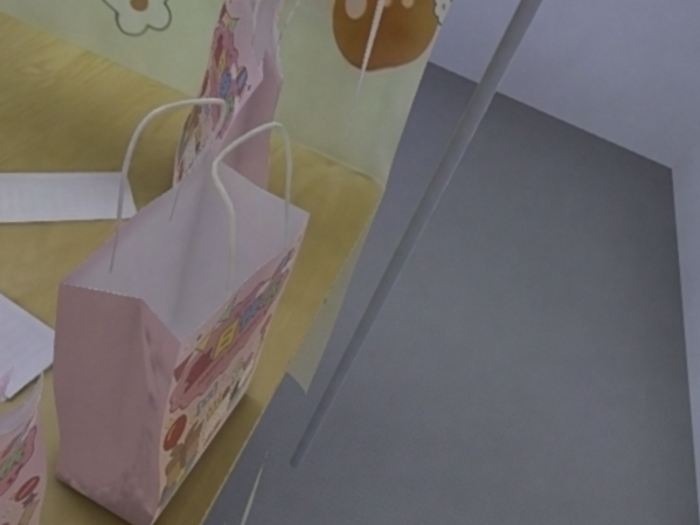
Q1. What's the camera's distance to the pink paper bag near (x=233, y=78)?
A1. 62.8 centimeters from the camera.

Q2. Give me the depth of pixel (x=573, y=305).
A2. That's 209.2 centimeters.

Q3. Tell me the distance from the camera to pixel (x=380, y=399).
A3. It's roughly 164.0 centimeters from the lens.

Q4. Say the depth of the white paper slip near (x=19, y=200).
A4. 70.4 centimeters from the camera.

Q5. For pixel (x=180, y=505) and pixel (x=348, y=209), which is farther from the camera?
A5. Pixel (x=348, y=209) is the more distant one.

Q6. How far back is pixel (x=293, y=426) relative to pixel (x=178, y=456), as seen by the camera?
A6. Depth difference is 103.4 centimeters.

